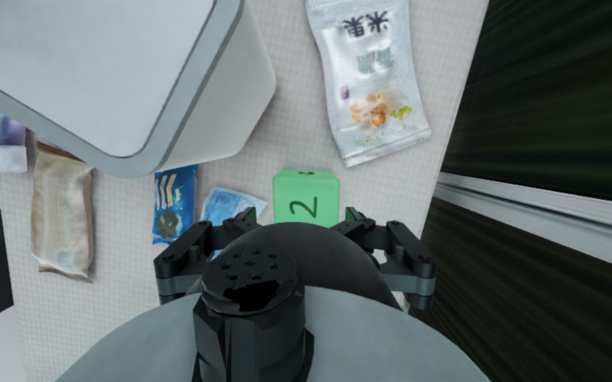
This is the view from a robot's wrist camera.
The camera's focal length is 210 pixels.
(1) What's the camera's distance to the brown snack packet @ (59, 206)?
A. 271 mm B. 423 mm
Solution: A.
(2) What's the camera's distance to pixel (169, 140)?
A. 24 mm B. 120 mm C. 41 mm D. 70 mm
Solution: B.
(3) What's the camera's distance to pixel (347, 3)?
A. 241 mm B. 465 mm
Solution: A.
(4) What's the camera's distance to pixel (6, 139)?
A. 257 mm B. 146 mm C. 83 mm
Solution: A.
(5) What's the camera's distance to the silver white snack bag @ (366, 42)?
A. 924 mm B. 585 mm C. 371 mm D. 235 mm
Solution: D.
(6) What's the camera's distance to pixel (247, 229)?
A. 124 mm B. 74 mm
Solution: A.
